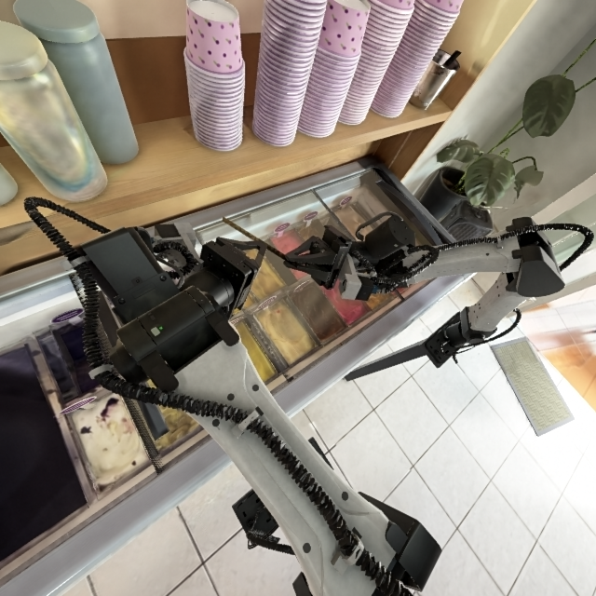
- For the jar @ (x=23, y=103) and the potted plant @ (x=547, y=100), which is farther from the camera?
- the potted plant
- Please identify which of the point at (x=413, y=40) and the point at (x=88, y=338) is nearest the camera.
- the point at (x=88, y=338)
- Is the spatula @ (x=233, y=225) farther from the camera than the point at (x=46, y=227), or is it the other way around?
- the spatula @ (x=233, y=225)
- distance the spatula @ (x=233, y=225) and the point at (x=315, y=9)
Use centimeters.
- 35 centimeters
- The point at (x=140, y=300) vs the point at (x=315, y=9): is the first one farther from the camera? (yes/no)
- no
- What distance is the point at (x=80, y=70) from the camera at? Use centimeters.
- 34 centimeters
- How far does the camera sit from the point at (x=15, y=315)? Use centimeters.
- 63 centimeters
